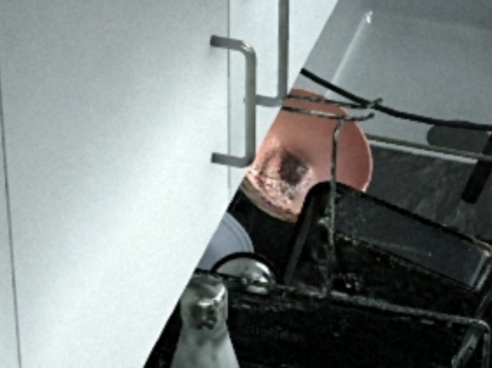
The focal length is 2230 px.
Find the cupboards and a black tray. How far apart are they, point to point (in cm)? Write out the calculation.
Cupboards: at (114, 235), depth ≈ 144.1 cm
Black tray: at (380, 249), depth ≈ 201.7 cm
Difference in the image plane ≈ 25.5 cm
Depth difference = 201.7 − 144.1 = 57.6 cm
Distance = √(difference in the image plane² + depth difference²) = √(25.5² + 57.6²) = 63.0 cm
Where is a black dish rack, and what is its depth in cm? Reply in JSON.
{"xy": [365, 337], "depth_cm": 207.3}
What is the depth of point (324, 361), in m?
2.108
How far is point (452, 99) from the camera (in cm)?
287.4
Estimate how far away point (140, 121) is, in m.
1.451
